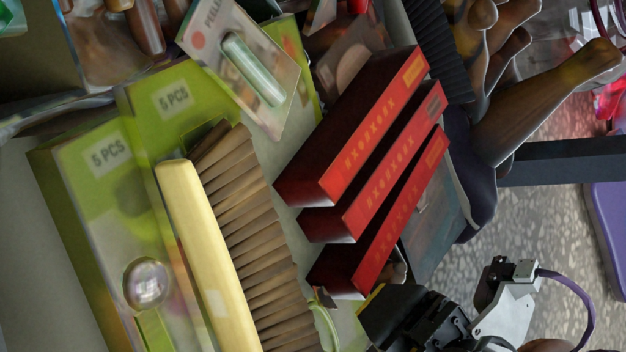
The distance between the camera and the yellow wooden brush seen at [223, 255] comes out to 78.7 cm.
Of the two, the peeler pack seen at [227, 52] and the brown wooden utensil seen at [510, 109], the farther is the brown wooden utensil.
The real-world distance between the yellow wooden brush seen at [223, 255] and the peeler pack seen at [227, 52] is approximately 17.0 cm.
